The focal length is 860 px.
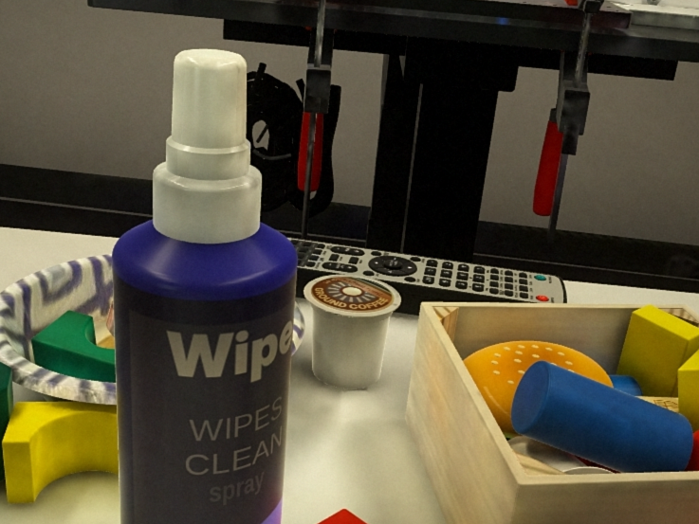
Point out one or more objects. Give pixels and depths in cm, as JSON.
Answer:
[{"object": "small white cup", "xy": [350, 351], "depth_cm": 42.0}, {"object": "spray bottle", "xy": [232, 335], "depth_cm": 21.9}, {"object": "blue toy", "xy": [544, 417], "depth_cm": 30.5}]

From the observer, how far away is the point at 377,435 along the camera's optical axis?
0.398m

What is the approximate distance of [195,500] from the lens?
237 millimetres

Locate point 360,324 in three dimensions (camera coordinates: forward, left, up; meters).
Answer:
(0.413, -0.005, -0.030)

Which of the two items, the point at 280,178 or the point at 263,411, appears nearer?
the point at 263,411

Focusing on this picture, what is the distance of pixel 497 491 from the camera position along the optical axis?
289 mm

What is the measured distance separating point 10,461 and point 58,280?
0.444ft

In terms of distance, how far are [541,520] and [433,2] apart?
0.520 m

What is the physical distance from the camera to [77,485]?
346mm

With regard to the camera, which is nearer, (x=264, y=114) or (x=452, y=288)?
(x=452, y=288)

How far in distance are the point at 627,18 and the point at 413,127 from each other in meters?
0.891

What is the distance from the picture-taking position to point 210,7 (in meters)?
0.670

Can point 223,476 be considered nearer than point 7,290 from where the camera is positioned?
Yes

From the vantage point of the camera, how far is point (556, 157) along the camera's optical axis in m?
0.753

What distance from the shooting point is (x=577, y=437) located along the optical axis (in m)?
0.308

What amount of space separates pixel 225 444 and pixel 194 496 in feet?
0.060

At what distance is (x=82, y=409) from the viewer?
0.344 meters

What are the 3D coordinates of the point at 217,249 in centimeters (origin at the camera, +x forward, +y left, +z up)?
(21.8, 3.4, 0.3)
